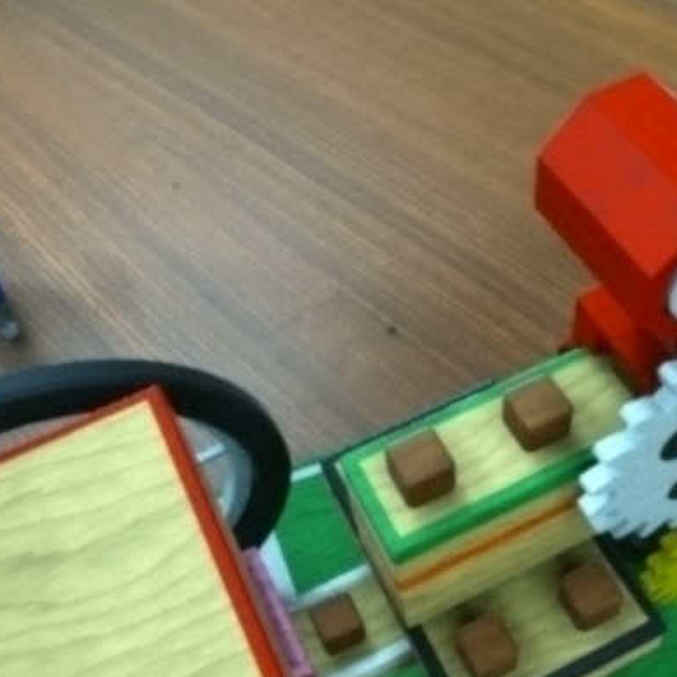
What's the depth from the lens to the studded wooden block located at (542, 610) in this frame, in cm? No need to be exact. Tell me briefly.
Roughly 23 centimeters from the viewpoint.
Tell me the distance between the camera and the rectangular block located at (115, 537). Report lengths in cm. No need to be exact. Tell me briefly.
I'd estimate 19 centimeters.
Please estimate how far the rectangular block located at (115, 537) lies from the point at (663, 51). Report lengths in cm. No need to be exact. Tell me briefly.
Straight line: 47 centimeters.
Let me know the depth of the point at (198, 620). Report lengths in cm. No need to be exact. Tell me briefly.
18 centimeters or so.
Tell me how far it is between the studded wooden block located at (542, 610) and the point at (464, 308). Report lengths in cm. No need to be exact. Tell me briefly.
Looks like 20 centimeters.
